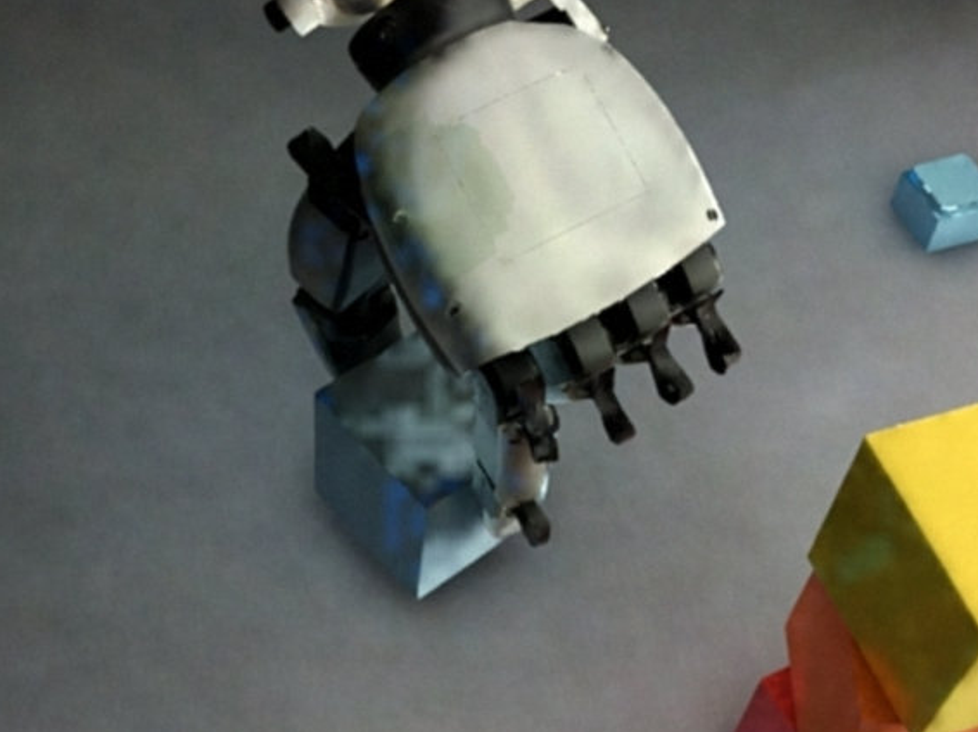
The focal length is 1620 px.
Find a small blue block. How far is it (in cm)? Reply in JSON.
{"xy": [944, 220], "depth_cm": 66.3}
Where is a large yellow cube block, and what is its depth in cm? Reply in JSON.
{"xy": [973, 508], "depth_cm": 38.9}
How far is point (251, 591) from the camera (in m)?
0.59
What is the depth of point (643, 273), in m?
0.45
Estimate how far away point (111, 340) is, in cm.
65.6
